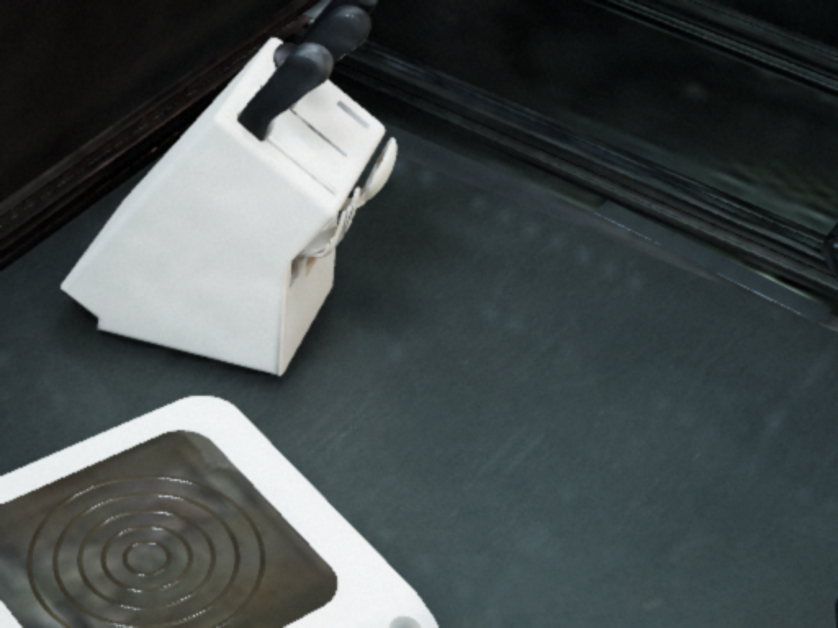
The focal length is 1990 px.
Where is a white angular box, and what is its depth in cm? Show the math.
Pixel: (203, 280)
Endpoints: (159, 344), (346, 95)
Apparent size = sqrt((346 - 159)^2 + (344 - 95)^2) = 311 px
True size ≈ 14.2 cm
Depth = focal length * true size / apparent size = 1990 * 14.2 / 311 = 90.9 cm
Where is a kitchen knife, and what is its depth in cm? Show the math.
Pixel: (333, 35)
Endpoints: (325, 18), (355, 48)
Apparent size = sqrt((355 - 325)^2 + (48 - 18)^2) = 42 px
True size ≈ 1.7 cm
Depth = focal length * true size / apparent size = 1990 * 1.7 / 42 = 80.5 cm
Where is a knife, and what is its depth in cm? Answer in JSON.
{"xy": [295, 85], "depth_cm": 79.9}
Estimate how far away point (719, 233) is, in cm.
100.6
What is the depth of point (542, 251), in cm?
99.0
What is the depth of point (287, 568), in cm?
76.7
